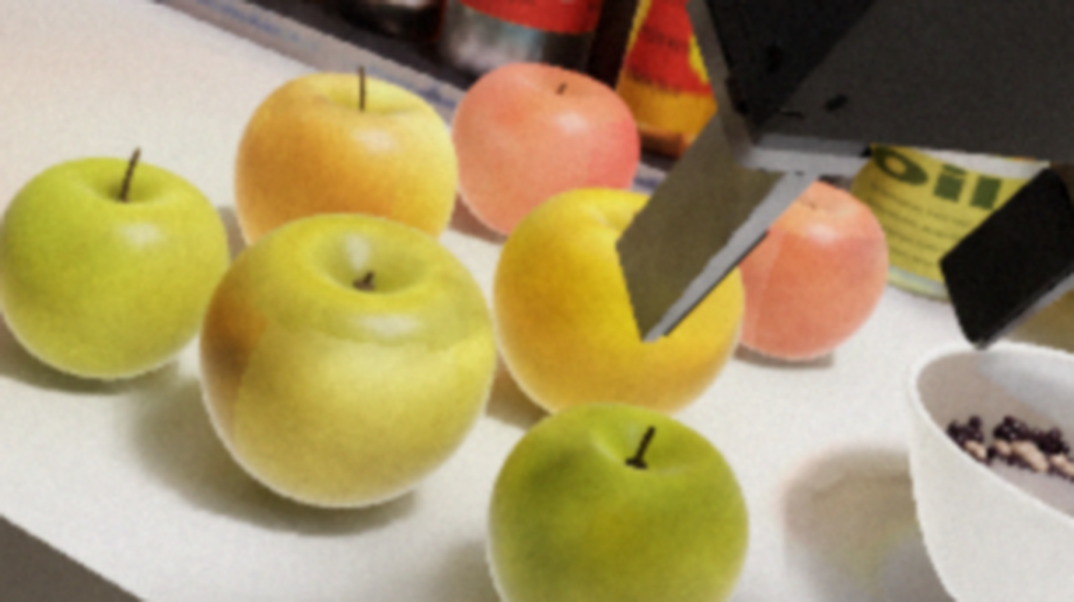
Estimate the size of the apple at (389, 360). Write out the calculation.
True size ≈ 7.7 cm
Opposite edges: (199, 360), (496, 360)
Size in pixels = 496 − 199 = 297 px
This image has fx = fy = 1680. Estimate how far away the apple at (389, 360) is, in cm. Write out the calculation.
Distance = focal length × true size ÷ size in pixels = 1680 × 7.7 ÷ 297 = 43.6 cm
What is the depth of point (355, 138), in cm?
54.2
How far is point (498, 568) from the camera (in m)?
0.40
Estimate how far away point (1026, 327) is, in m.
0.73
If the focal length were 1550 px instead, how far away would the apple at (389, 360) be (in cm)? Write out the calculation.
Distance = focal length × true size ÷ size in pixels = 1550 × 7.7 ÷ 297 = 40.2 cm
